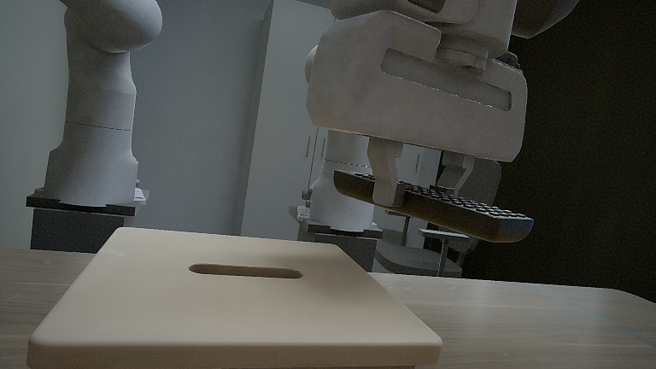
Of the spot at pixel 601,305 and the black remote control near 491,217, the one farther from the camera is the spot at pixel 601,305.
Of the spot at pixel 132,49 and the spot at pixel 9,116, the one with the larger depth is the spot at pixel 9,116.
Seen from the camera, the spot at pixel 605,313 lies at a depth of 61.6 cm.
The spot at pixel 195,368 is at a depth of 13.9 cm.
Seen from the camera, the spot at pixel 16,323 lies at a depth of 33.5 cm.
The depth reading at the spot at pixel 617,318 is 60.5 cm.
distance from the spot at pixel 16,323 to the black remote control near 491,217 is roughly 37.4 cm
